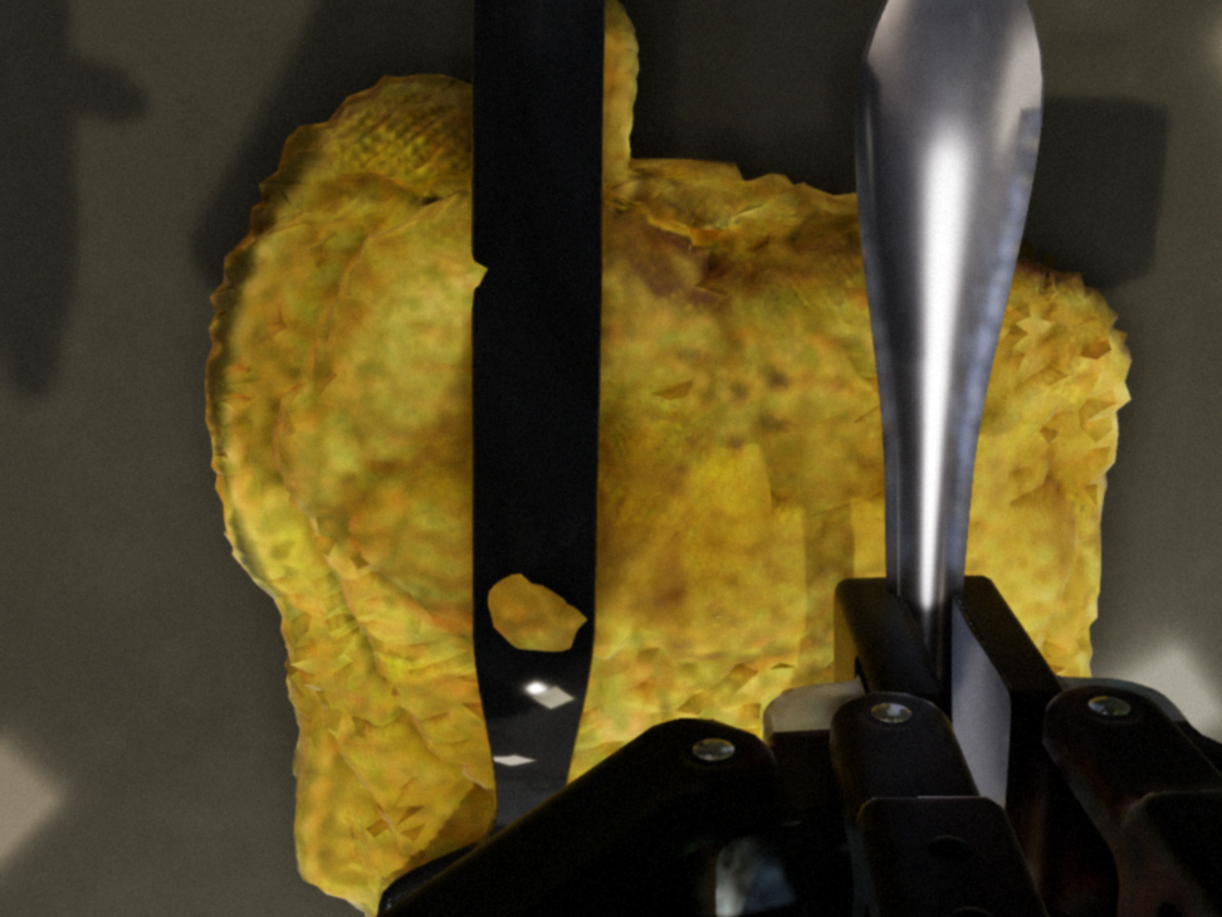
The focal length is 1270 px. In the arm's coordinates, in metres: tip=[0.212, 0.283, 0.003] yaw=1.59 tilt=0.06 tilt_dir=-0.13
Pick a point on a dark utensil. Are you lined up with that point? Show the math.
Dark utensil: at (536, 59)
Going straight down, the gripper lands at: (853, 501)
Gap right in the image ~ -0.051 m
Gap up in the image ~ 0.074 m
Image right, in the arm's axes = (cos(yaw), sin(yaw)) = (cos(1.59), sin(1.59)) = (-0.019, 1.000)
Image up, in the arm's axes = (-sin(yaw), cos(yaw)) = (-1.000, -0.019)
Move = gap right * image right + gap up * image up = -0.051 * (-0.019, 1.000) + 0.074 * (-1.000, -0.019) = (-0.073, -0.052) m
Target = tip + move = (0.212, 0.283) + (-0.073, -0.052) = (0.139, 0.231) m
Distance to move = sqrt((-0.073)**2 + (-0.052)**2) = 0.090 m
Lined up (within 0.02 m)? 0.090 >= 0.02, so no
